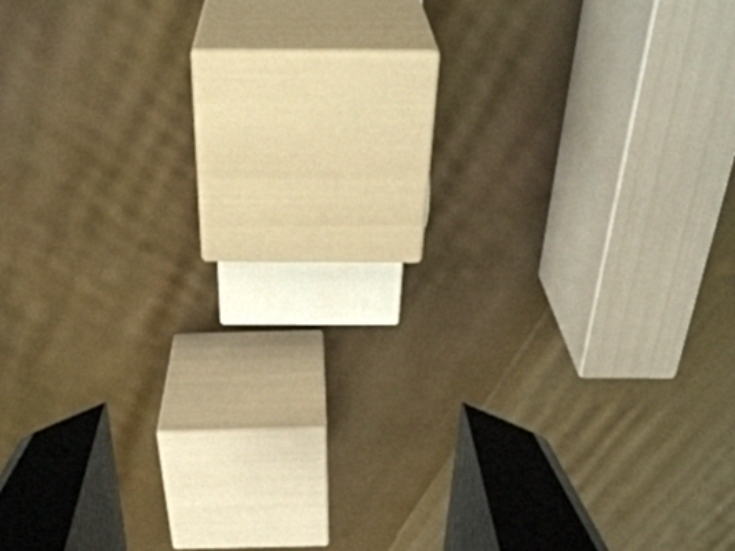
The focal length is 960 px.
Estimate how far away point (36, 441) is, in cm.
11.4
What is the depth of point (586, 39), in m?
0.14
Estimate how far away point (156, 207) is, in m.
0.17
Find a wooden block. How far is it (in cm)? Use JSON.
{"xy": [222, 464], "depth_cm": 16.2}
